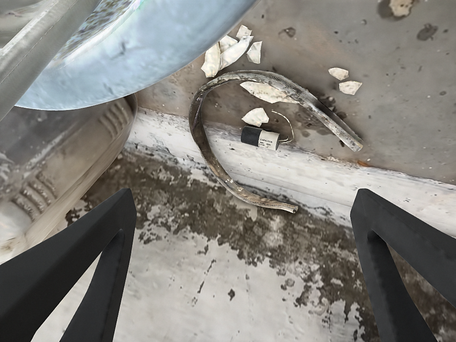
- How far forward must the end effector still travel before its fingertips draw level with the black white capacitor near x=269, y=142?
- approximately 318 mm
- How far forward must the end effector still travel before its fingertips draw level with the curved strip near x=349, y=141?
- approximately 270 mm
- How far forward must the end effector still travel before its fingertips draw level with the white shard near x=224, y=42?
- approximately 342 mm
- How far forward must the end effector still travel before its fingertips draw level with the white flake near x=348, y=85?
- approximately 284 mm
